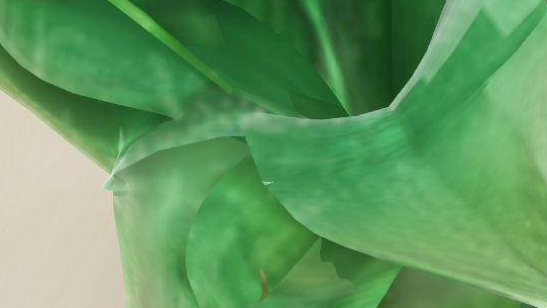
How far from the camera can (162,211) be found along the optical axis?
0.295 metres

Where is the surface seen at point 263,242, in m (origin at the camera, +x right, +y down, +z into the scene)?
(-0.002, 0.015, 0.296)

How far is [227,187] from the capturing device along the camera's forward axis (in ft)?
0.990

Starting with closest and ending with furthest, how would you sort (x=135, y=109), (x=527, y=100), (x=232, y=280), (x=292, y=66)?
(x=527, y=100), (x=232, y=280), (x=135, y=109), (x=292, y=66)

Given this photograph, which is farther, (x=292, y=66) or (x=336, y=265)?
(x=292, y=66)

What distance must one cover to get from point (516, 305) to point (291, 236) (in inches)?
1.72

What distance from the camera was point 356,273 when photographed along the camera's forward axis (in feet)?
0.936

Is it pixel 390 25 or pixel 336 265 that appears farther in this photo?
pixel 390 25

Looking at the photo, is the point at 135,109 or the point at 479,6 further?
the point at 135,109

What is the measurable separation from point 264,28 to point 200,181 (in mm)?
37

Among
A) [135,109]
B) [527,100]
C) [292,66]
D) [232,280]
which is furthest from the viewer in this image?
[292,66]

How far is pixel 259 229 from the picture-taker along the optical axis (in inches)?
11.73

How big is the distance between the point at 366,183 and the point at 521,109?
0.091ft

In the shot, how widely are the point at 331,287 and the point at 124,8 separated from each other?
0.212 ft

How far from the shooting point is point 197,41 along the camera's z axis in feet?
1.037

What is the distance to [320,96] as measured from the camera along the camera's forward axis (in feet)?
1.115

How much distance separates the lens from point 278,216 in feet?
0.990

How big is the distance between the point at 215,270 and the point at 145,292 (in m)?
0.014

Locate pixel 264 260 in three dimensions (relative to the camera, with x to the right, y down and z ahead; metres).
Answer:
(-0.001, 0.018, 0.293)

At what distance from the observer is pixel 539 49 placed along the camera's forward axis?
0.268 metres

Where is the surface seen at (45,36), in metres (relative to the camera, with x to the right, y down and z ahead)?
(-0.039, -0.020, 0.304)

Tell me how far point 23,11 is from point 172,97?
0.030 meters

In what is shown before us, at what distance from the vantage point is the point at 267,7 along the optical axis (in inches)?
11.97
